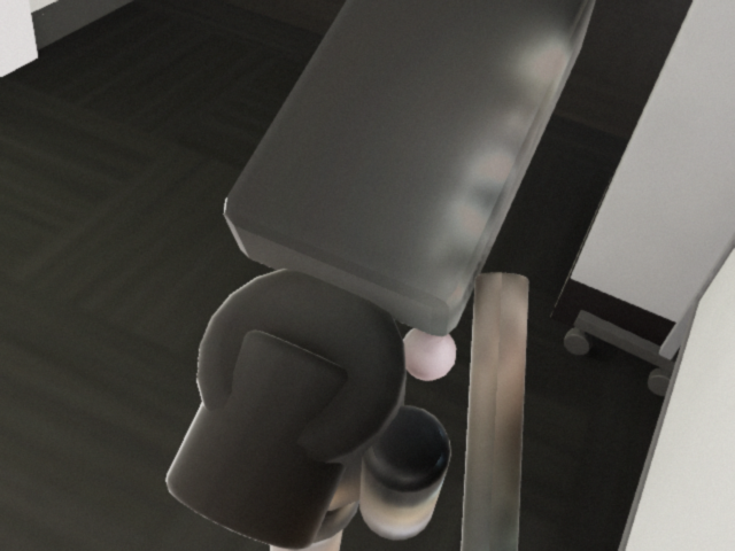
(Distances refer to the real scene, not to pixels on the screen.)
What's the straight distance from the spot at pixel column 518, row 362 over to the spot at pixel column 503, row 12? 7.5 cm
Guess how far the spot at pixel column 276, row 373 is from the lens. 14.2 cm
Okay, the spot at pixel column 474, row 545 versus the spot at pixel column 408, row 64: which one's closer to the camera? the spot at pixel column 474, row 545
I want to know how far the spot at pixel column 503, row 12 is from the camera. 16.2 cm
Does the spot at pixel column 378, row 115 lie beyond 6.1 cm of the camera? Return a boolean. true
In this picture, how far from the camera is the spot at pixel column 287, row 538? 14.1 cm
